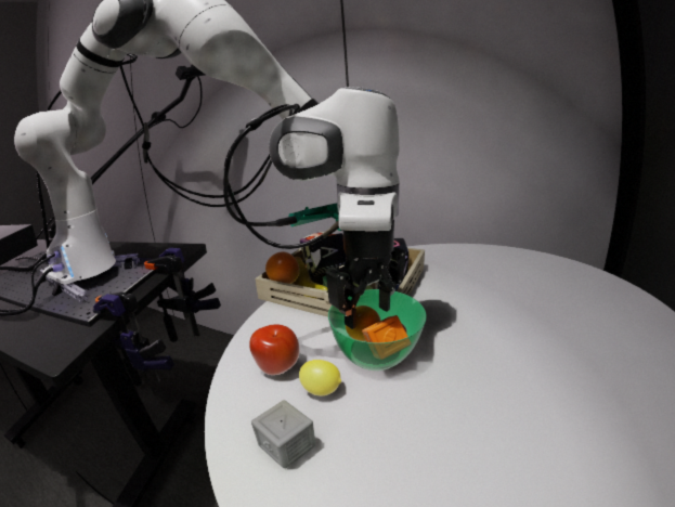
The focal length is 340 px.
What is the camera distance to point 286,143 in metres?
0.419

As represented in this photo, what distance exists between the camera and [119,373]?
2.631ft

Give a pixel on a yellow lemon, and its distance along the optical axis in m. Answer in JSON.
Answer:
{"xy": [315, 380], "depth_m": 0.439}

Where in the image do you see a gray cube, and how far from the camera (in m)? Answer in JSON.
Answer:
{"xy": [284, 421], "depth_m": 0.356}

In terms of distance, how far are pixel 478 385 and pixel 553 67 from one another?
984mm

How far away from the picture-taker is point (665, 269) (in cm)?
65.2

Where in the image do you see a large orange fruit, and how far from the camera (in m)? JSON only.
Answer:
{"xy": [280, 270], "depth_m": 0.684}

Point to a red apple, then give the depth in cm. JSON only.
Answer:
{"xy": [264, 342], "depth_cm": 47.3}

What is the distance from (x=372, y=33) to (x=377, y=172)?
0.848 metres

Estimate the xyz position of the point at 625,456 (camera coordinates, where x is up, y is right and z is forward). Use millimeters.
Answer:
(-273, 382, 272)

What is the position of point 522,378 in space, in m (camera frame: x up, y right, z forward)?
(-0.199, 0.292, 0.453)

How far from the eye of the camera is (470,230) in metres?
1.127

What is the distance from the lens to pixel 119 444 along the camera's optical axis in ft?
3.381

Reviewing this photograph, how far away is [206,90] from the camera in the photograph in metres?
1.267

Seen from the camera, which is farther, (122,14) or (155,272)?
(155,272)

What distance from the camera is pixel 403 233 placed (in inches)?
48.11

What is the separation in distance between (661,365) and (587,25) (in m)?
1.007

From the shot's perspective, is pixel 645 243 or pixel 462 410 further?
pixel 645 243

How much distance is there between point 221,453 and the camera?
36.1 cm

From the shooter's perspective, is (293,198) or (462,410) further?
(293,198)

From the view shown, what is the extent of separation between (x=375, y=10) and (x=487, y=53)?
1.319 feet
